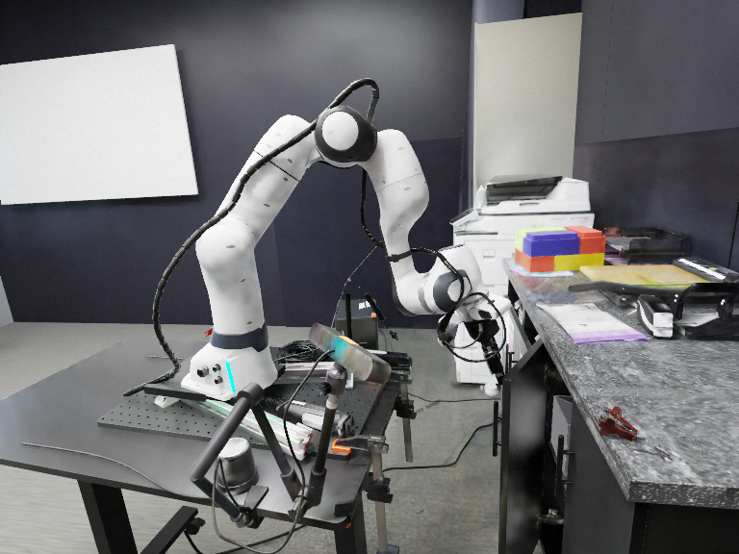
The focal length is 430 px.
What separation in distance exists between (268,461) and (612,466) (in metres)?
0.599

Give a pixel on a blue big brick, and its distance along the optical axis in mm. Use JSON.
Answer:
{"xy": [533, 249], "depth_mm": 1663}

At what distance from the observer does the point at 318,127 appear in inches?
31.55

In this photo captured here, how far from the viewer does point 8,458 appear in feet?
2.860

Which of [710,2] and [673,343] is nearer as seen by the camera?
[673,343]

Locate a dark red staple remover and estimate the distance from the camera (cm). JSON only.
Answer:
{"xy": [629, 432], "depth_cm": 68.8}

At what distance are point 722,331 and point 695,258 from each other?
1.802 ft

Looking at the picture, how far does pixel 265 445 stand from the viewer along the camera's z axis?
0.849m

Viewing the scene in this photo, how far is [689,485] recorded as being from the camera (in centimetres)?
59.6

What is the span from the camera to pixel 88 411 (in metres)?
1.032

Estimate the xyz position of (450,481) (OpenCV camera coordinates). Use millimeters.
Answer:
(345, 868, 1805)

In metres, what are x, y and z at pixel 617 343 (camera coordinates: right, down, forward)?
(0.604, 0.163, 1.036)

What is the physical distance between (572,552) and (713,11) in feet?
5.534

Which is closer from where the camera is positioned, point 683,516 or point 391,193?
point 683,516

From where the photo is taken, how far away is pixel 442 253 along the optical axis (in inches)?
37.95

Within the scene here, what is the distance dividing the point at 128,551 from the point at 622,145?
263.8 cm

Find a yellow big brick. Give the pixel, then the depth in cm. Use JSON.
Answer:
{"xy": [566, 264], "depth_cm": 167.7}

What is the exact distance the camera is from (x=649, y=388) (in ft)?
2.750

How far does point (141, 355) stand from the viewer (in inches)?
52.54

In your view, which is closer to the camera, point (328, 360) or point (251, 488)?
point (251, 488)
